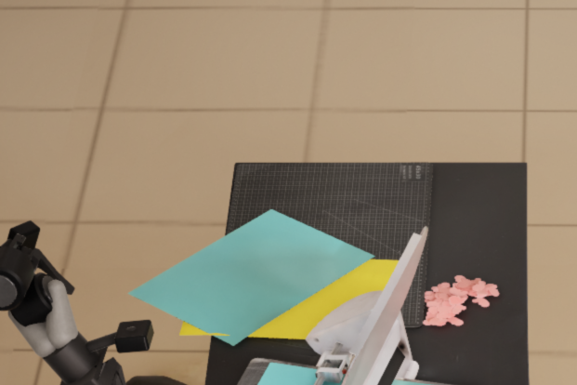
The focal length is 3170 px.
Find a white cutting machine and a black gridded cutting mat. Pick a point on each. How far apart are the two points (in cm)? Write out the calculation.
White cutting machine: at (360, 348), depth: about 399.3 cm
Black gridded cutting mat: at (312, 199), depth: about 474.6 cm
Difference across the image: about 24.5 cm
Depth difference = 474.6 - 399.3 = 75.3 cm
Straight-line distance = sqrt(difference across the image^2 + depth difference^2) = sqrt(24.5^2 + 75.3^2) = 79.2 cm
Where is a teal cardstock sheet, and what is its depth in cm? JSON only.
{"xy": [216, 285], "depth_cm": 455.3}
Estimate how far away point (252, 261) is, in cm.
460.2
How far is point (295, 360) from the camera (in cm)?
440.0
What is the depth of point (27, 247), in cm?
434.7
